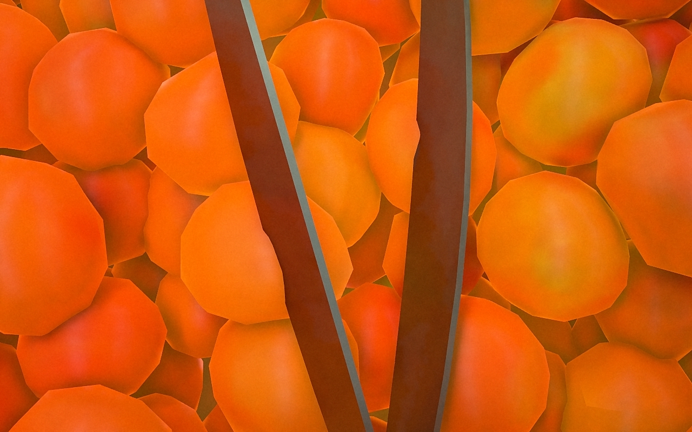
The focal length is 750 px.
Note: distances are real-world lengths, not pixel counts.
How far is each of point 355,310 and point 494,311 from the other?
31 mm

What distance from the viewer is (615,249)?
0.138 meters

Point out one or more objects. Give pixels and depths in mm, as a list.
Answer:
- flat strip (434, 115): 139 mm

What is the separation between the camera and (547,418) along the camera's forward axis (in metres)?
0.150

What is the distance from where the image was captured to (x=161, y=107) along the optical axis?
0.132m

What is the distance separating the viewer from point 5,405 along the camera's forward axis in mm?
135

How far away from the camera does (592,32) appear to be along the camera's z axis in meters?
0.147

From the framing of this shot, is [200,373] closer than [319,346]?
No

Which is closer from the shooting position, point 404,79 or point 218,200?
point 218,200

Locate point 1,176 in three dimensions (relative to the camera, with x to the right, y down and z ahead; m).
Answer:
(-0.059, -0.007, 0.128)

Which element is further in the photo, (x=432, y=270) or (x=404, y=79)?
(x=404, y=79)

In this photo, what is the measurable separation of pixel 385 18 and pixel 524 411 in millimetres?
87

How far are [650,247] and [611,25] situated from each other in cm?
4.7

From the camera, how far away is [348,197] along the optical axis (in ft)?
0.484

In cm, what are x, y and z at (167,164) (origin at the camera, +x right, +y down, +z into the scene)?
(-3.2, -0.9, 13.4)

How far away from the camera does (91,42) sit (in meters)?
0.143

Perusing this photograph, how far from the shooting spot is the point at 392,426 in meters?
0.137

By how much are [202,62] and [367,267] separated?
61mm
